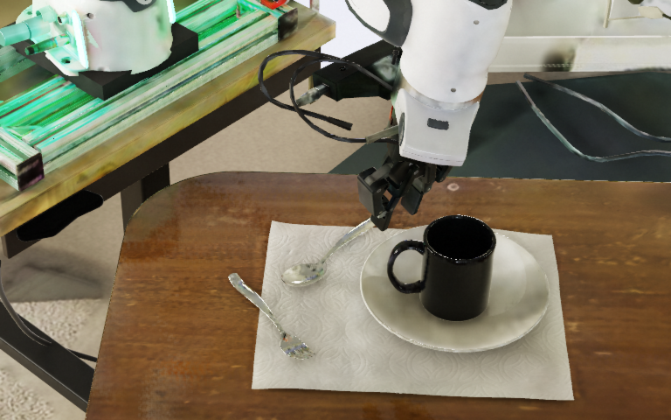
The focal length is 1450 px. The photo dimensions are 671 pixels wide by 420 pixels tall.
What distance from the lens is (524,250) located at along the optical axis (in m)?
1.74

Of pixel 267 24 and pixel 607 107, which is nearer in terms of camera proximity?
pixel 267 24

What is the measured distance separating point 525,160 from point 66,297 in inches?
41.69

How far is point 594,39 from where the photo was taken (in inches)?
136.48

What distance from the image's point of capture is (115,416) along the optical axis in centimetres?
156.4

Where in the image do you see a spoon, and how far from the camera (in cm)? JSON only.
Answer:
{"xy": [308, 276], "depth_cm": 173.9}

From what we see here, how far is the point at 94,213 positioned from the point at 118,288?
136.6 cm

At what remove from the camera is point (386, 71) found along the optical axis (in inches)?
58.45

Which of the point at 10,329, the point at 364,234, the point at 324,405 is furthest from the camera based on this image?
the point at 10,329

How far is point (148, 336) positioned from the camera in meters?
1.66

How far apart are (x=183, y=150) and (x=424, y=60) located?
0.68 m

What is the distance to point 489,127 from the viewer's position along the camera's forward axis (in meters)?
3.33

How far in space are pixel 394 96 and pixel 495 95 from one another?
6.594 feet

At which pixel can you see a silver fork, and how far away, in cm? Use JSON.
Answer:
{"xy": [295, 344], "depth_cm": 164.9}

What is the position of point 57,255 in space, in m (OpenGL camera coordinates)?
(-0.566, -0.093, -2.957)

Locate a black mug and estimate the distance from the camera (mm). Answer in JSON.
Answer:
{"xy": [453, 249], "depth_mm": 1702}

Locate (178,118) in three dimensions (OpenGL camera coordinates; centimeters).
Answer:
(-20.9, 12.2, -193.9)

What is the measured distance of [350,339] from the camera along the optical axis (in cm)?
165.8

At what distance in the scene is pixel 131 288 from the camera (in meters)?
1.72
